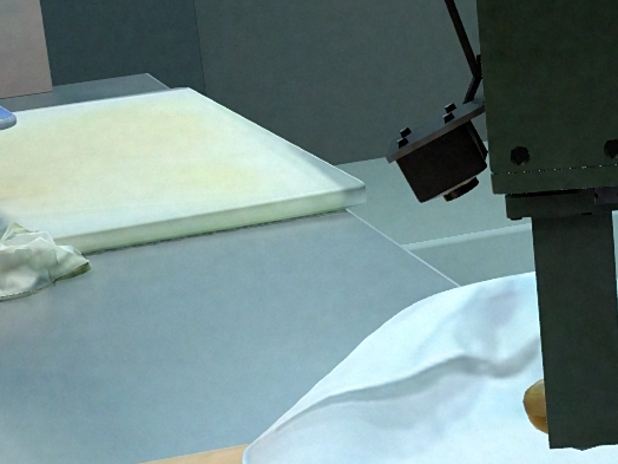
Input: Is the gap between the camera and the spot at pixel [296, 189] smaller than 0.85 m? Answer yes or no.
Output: no
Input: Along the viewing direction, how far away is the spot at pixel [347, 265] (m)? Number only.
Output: 1.55
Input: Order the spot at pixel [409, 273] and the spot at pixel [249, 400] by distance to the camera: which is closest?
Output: spot at pixel [249, 400]
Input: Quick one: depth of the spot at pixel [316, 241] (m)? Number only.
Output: 1.63
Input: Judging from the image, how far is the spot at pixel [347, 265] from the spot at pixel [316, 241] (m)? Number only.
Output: 0.09
